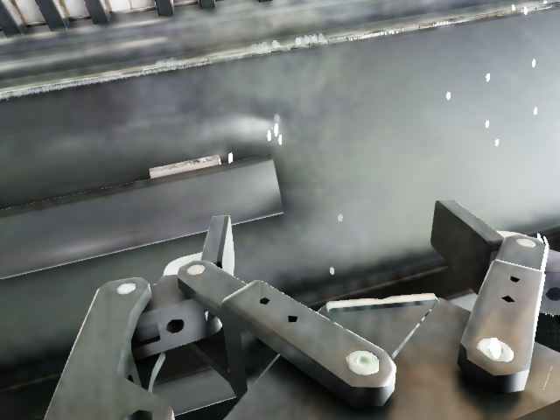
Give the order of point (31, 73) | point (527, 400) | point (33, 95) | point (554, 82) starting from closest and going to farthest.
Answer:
point (527, 400) → point (33, 95) → point (31, 73) → point (554, 82)

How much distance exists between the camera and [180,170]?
22.5 centimetres

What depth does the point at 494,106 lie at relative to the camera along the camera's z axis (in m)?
0.261

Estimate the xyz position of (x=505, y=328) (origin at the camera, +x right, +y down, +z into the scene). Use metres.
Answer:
(0.046, 0.024, 0.076)

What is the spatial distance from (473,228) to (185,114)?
16.7 cm

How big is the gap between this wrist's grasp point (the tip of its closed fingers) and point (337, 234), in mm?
86

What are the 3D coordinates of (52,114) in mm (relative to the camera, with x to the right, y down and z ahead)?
(-127, -54, 209)

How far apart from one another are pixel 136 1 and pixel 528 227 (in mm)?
324

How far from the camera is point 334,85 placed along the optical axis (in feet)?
0.779

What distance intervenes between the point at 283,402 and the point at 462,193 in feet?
0.785

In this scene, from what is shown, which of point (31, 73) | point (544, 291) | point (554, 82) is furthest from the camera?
point (554, 82)

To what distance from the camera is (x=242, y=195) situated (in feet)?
0.745

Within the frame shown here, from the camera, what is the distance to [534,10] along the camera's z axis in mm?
257

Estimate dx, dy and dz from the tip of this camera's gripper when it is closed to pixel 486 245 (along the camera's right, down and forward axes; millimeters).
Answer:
(46, 9, -48)

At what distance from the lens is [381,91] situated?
244mm

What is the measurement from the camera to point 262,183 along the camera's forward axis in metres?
0.228

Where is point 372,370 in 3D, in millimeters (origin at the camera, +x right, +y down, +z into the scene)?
(17, 29, 68)

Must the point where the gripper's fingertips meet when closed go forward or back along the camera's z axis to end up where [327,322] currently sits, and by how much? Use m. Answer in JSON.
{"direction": "back", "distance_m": 0.090}

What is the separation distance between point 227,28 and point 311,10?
0.062 meters

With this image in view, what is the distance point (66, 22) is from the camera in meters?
0.245

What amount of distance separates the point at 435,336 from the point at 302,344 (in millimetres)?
32

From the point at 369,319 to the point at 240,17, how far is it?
23.7 cm

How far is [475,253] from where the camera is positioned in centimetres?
12.9

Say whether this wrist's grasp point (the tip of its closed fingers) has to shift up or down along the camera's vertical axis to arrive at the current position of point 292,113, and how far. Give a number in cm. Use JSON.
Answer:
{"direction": "up", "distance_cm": 6.3}

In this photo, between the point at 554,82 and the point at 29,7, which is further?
the point at 554,82

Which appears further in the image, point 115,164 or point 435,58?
point 435,58

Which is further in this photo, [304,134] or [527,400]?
[304,134]
